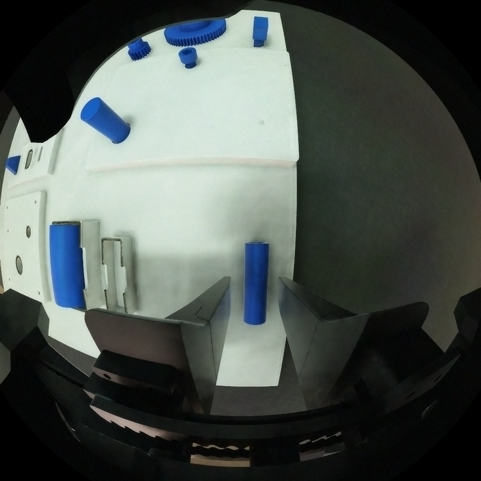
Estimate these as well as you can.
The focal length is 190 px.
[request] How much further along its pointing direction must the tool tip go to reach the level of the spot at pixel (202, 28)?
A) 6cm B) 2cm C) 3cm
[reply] A
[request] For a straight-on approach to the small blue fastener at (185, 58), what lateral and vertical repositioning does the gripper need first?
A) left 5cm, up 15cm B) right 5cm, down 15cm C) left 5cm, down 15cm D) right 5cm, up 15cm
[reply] A
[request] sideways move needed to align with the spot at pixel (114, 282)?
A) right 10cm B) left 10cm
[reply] B
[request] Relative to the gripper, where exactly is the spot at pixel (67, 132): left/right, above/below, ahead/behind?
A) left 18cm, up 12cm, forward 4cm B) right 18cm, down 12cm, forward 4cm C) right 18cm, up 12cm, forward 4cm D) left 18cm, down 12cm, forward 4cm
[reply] A
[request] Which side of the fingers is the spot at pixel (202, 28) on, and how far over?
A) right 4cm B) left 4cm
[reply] B
